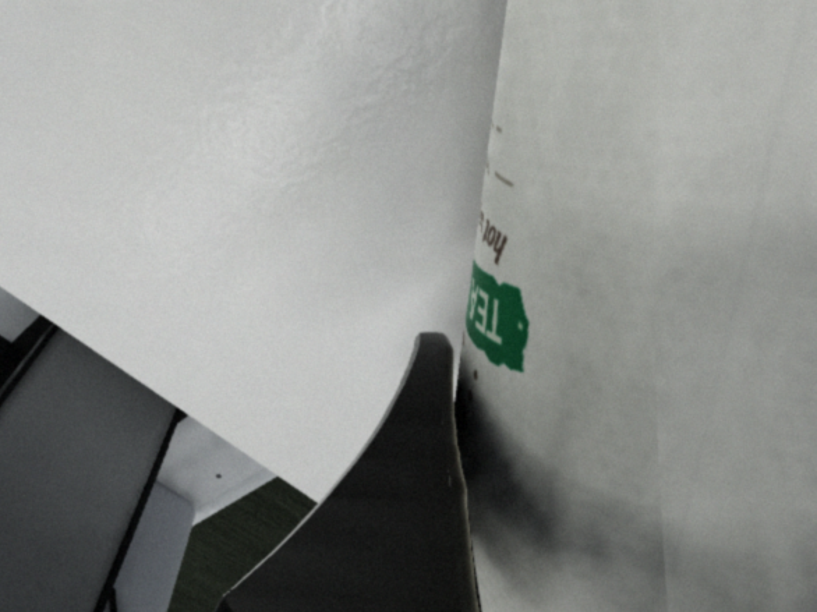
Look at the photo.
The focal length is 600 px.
To line the gripper up with the surface at (133, 239), it should move eleven centimetres left and one centimetre up.
Among the surface at (307, 16) and the surface at (10, 194), the end effector's fingertips are closer to the surface at (307, 16).
